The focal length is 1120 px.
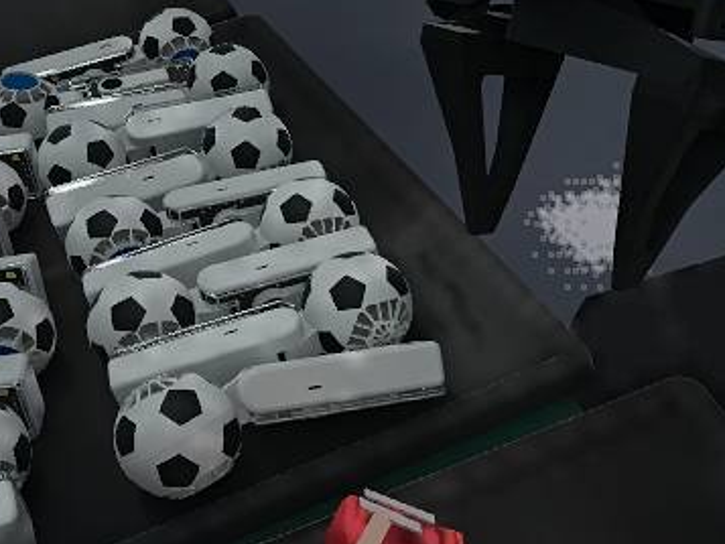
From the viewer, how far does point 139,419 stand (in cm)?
55.5

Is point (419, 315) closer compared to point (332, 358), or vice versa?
point (332, 358)

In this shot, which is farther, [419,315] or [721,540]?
[419,315]

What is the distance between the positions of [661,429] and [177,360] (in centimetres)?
26.0

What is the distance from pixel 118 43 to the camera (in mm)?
941

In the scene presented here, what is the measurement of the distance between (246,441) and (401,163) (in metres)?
0.267

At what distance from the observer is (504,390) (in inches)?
23.61

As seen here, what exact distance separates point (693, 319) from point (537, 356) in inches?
31.98

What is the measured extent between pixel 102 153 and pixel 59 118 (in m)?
0.082

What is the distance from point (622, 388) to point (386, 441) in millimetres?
781

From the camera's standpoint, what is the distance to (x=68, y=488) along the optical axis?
0.607 metres

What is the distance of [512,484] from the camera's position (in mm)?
561

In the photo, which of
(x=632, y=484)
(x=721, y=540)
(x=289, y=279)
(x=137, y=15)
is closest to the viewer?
(x=721, y=540)

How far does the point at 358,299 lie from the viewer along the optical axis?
0.614 meters

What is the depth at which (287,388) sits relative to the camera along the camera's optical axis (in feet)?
1.874

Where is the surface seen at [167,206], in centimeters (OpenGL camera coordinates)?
(-12.6, 4.3, -73.1)

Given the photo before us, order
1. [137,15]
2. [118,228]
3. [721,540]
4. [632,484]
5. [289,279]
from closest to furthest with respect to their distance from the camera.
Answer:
1. [721,540]
2. [632,484]
3. [289,279]
4. [118,228]
5. [137,15]

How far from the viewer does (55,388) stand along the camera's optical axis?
26.56 inches

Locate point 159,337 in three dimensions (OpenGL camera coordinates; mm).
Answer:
(-112, -37, -626)

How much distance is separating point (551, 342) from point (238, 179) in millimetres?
245

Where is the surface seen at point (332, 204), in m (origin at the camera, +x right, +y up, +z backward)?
(-0.019, 0.042, -0.694)

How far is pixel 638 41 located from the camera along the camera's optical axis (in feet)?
1.091

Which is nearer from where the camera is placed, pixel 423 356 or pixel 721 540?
pixel 721 540
